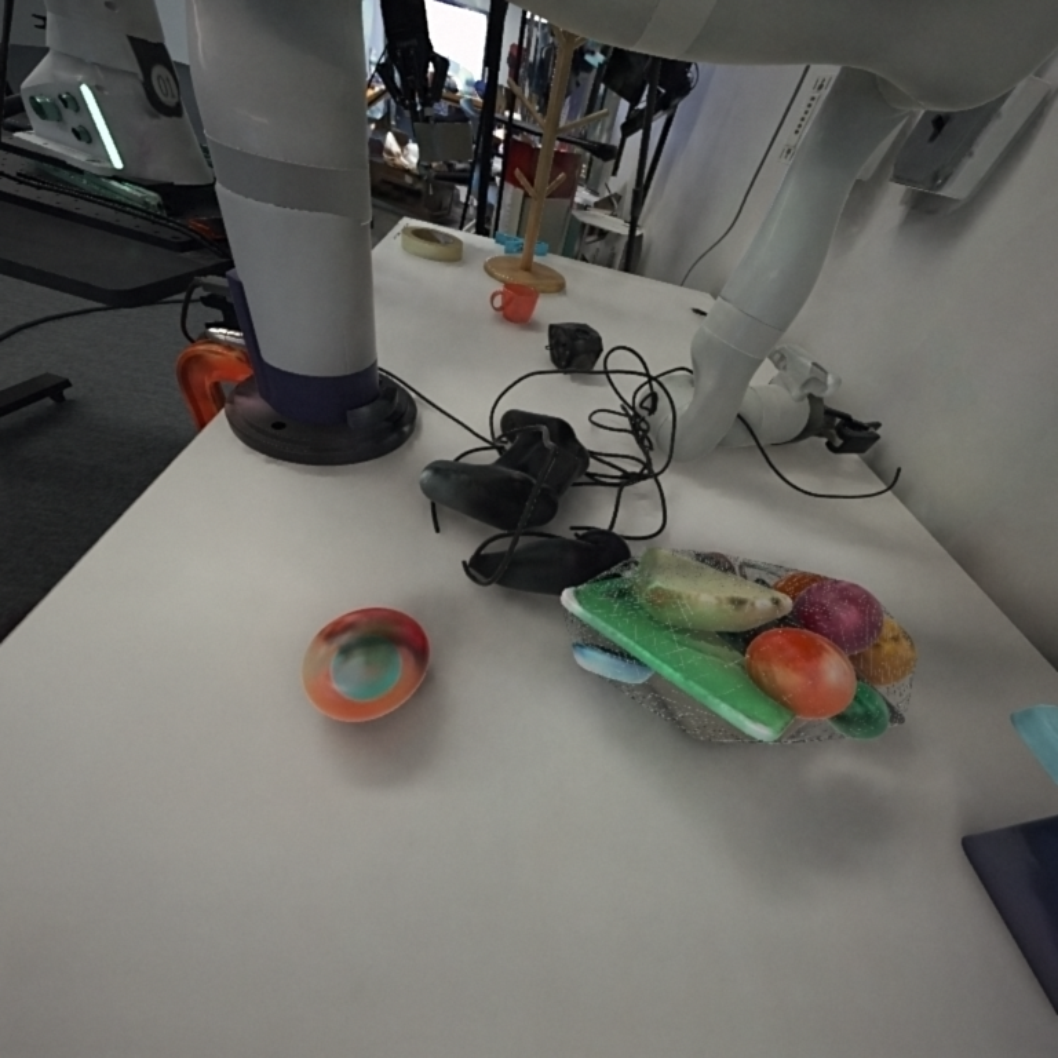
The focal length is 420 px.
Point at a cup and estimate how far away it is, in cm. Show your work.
Location: (520, 302)
Edge pixels: (491, 294), (534, 309)
Span in the image = √((534 − 491)² + (309 − 294)²) = 46 px
Actual span ≈ 6.8 cm
Distance = focal length × actual span / span in the image = 420 × 6.8 / 46 = 62.1 cm
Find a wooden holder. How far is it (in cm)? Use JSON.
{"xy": [498, 269], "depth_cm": 78.3}
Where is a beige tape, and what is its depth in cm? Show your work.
Location: (419, 241)
Edge pixels: (401, 238), (462, 250)
Span in the image = √((462 − 401)² + (250 − 238)²) = 62 px
Actual span ≈ 11.3 cm
Distance = focal length × actual span / span in the image = 420 × 11.3 / 62 = 76.5 cm
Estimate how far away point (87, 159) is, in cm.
55.0
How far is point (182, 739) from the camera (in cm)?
20.4
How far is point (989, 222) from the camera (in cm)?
48.7
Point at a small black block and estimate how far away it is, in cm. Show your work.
Location: (582, 342)
Edge pixels: (548, 344), (603, 347)
Span in the image = √((603 − 548)² + (347 − 344)²) = 55 px
Actual span ≈ 7.4 cm
Distance = focal length × actual span / span in the image = 420 × 7.4 / 55 = 56.5 cm
